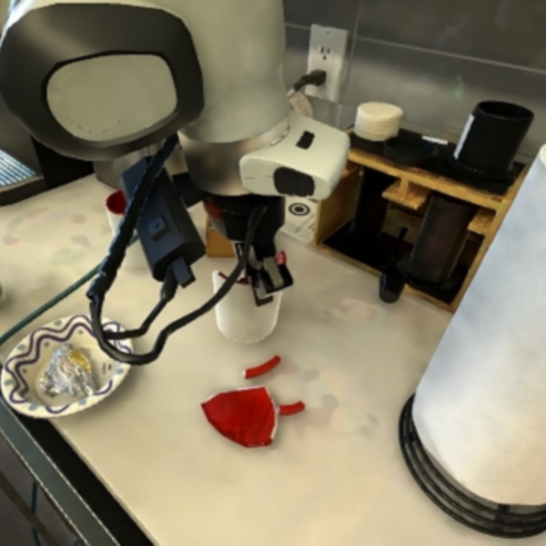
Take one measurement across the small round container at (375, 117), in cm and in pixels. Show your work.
Real size ≈ 6.1 cm
Endpoints: (356, 117), (398, 125)
Size in the image = √((398 - 356)² + (125 - 117)²) = 43 px
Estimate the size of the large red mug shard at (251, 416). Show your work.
Real size ≈ 7.6 cm
Endpoints: (211, 423), (277, 413)
Size in the image = √((277 - 211)² + (423 - 413)²) = 67 px
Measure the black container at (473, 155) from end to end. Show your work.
Real size ≈ 10.7 cm
Endpoints: (476, 180), (500, 101)
Size in the image = √((500 - 476)² + (180 - 101)²) = 83 px
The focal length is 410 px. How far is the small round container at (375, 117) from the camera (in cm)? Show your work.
Depth = focal length · real size / size in the image = 410 · 6.1 / 43 = 58.2 cm
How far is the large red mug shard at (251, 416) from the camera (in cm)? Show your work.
Depth = focal length · real size / size in the image = 410 · 7.6 / 67 = 46.5 cm
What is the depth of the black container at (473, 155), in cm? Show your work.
Depth = focal length · real size / size in the image = 410 · 10.7 / 83 = 52.9 cm
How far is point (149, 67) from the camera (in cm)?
22.1
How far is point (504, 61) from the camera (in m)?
0.539
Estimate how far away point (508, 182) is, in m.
0.512
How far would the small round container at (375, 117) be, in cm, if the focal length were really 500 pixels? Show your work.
Depth = focal length · real size / size in the image = 500 · 6.1 / 43 = 70.9 cm
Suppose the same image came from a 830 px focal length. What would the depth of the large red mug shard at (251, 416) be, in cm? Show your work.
Depth = focal length · real size / size in the image = 830 · 7.6 / 67 = 94.1 cm
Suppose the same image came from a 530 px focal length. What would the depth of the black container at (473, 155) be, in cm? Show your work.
Depth = focal length · real size / size in the image = 530 · 10.7 / 83 = 68.3 cm
